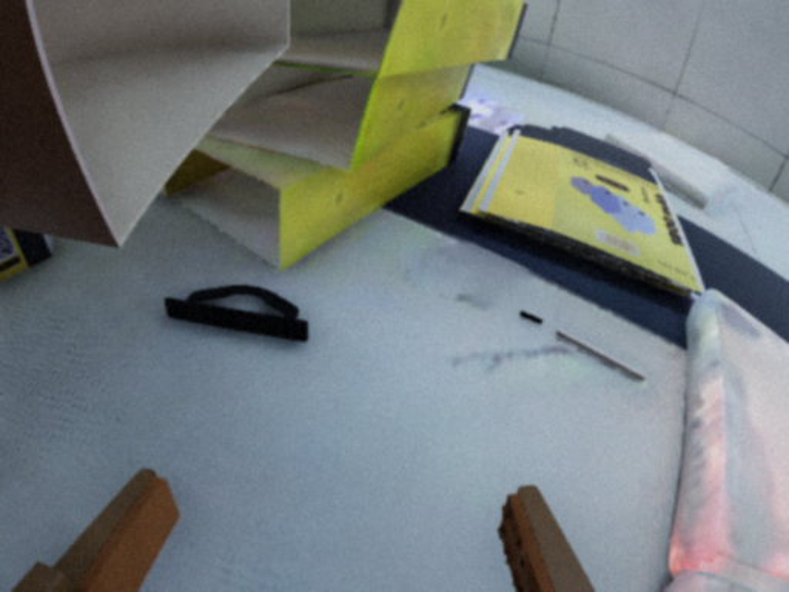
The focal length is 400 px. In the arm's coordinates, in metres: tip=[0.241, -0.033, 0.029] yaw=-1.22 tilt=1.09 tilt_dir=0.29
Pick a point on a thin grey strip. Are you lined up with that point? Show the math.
Thin grey strip: pixel (561, 333)
Spot straight below the gripper: (330, 548)
Error right in the image ≈ 0.094 m
Error up in the image ≈ 0.090 m
Image right, in the arm's axes = (cos(yaw), sin(yaw)) = (cos(-1.22), sin(-1.22)) = (0.344, -0.939)
Image up, in the arm's axes = (-sin(yaw), cos(yaw)) = (0.939, 0.344)
Move = error right × image right + error up × image up = 0.094 × (0.344, -0.939) + 0.090 × (0.939, 0.344) = (0.117, -0.057) m
Target = tip + move = (0.241, -0.033) + (0.117, -0.057) = (0.358, -0.090) m
Distance to move = √(0.117² + (-0.057)²) = 0.130 m
Lined up (within 0.02 m)? 0.130 ≥ 0.02, so no
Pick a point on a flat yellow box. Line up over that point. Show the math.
Flat yellow box: pixel (549, 188)
Spot straight below the gripper: (330, 548)
Error right in the image ≈ 0.122 m
Error up in the image ≈ 0.212 m
Image right, in the arm's axes = (cos(yaw), sin(yaw)) = (cos(-1.22), sin(-1.22)) = (0.344, -0.939)
Image up, in the arm's axes = (-sin(yaw), cos(yaw)) = (0.939, 0.344)
Move = error right × image right + error up × image up = 0.122 × (0.344, -0.939) + 0.212 × (0.939, 0.344) = (0.241, -0.042) m
Target = tip + move = (0.241, -0.033) + (0.241, -0.042) = (0.482, -0.075) m
Distance to move = √(0.241² + (-0.042)²) = 0.245 m
Already lined up (within 0.02 m)? 0.245 ≥ 0.02, so no
